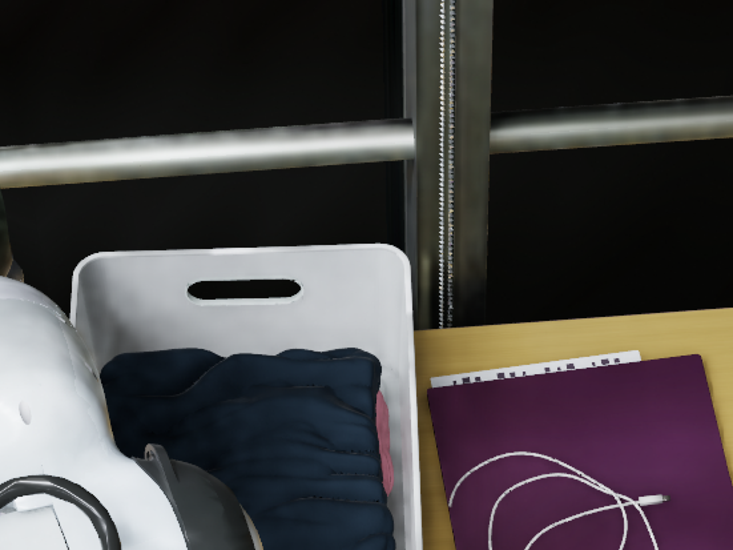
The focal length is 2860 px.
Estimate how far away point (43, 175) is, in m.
2.505
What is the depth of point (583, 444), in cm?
250.2
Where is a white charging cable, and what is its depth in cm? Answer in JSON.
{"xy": [648, 501], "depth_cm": 245.6}
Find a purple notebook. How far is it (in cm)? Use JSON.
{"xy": [707, 542], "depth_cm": 243.3}
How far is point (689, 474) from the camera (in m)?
2.477
